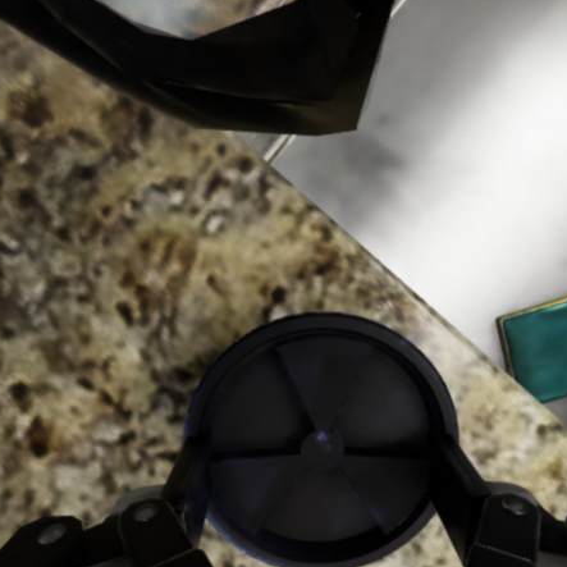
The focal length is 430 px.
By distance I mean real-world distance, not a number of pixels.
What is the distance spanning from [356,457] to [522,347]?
0.782ft

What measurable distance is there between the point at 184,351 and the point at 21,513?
0.335 feet

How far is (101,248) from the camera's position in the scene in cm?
17.4

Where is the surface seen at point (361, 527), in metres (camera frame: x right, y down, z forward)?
(0.028, 0.087, 0.142)

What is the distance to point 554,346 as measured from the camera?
12.26 inches

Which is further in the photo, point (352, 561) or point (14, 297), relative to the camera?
point (14, 297)

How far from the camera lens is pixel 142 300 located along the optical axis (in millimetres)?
175

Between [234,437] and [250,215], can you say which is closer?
[234,437]

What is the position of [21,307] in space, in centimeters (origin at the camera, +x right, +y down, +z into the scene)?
(-10.4, 1.1, 17.6)

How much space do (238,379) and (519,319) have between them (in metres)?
0.258

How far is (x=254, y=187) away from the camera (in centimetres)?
17.1

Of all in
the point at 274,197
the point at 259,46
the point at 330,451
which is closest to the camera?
the point at 259,46

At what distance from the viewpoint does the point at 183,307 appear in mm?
175

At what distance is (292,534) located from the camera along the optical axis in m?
0.142

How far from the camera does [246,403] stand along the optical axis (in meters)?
0.140

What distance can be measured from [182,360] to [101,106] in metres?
0.101

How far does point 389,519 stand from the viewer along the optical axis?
0.444 ft

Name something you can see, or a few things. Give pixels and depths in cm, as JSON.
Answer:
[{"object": "black sink stopper", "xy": [319, 501], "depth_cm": 14.2}]
